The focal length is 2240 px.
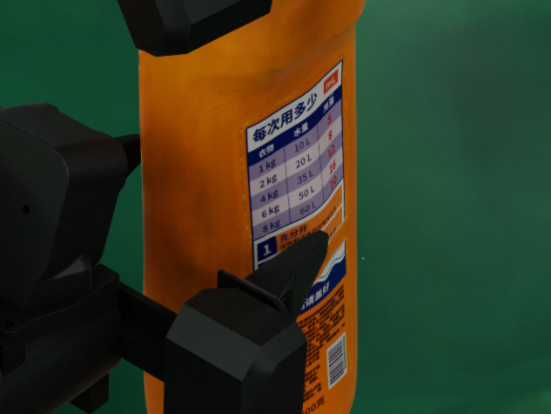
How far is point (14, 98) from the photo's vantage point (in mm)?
1454

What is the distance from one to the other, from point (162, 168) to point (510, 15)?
2.481ft

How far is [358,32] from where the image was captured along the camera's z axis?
59.84 inches

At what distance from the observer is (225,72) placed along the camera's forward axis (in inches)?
30.62

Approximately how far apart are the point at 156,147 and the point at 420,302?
0.506 metres

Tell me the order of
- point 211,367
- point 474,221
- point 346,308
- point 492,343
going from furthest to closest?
point 474,221 → point 492,343 → point 346,308 → point 211,367

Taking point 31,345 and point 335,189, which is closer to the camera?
point 31,345

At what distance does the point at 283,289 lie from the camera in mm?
785

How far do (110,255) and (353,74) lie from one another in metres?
0.515

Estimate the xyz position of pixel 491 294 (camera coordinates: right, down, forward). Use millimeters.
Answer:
(126, 51, 1309)

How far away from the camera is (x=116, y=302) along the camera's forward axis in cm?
76.3

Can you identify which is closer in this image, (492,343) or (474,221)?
(492,343)

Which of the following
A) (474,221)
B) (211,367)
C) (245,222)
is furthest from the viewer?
(474,221)

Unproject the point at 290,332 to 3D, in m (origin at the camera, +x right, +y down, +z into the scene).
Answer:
(0.005, 0.041, 0.741)

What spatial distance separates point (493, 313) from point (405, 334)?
0.055 metres

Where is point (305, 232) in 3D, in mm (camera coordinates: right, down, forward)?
(11, 9, 842)

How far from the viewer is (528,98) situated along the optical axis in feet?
4.799

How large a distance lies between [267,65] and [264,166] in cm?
4.9

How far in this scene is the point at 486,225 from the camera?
1359 mm

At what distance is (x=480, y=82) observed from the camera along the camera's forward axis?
4.844 feet

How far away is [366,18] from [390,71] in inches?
2.50

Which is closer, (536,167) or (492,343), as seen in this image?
(492,343)

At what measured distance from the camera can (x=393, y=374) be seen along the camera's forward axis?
1254 mm
